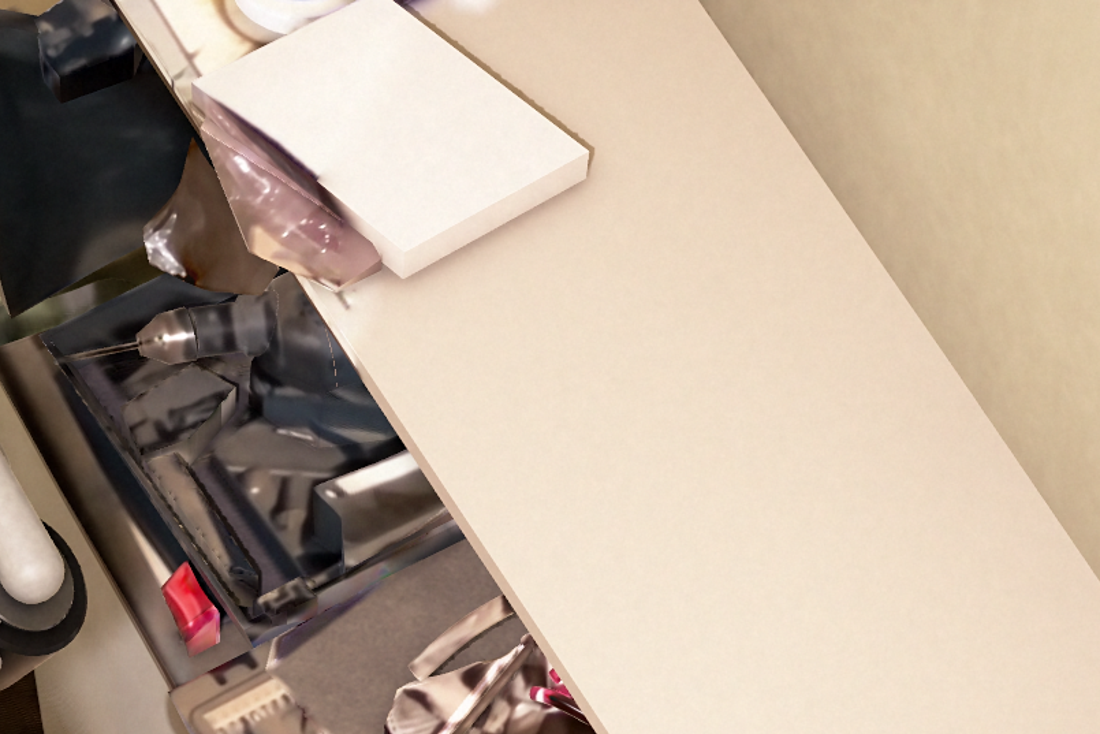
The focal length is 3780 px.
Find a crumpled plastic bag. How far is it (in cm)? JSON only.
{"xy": [228, 209], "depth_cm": 217.9}
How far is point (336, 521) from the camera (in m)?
2.548
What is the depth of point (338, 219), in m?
2.143
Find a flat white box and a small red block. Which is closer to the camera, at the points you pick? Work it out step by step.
Flat white box: pixel (342, 107), depth ≈ 217.0 cm
Small red block: pixel (193, 618), depth ≈ 251.0 cm
Compare the depths: 217.0 < 251.0
Answer: flat white box
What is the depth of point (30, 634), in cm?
203.2
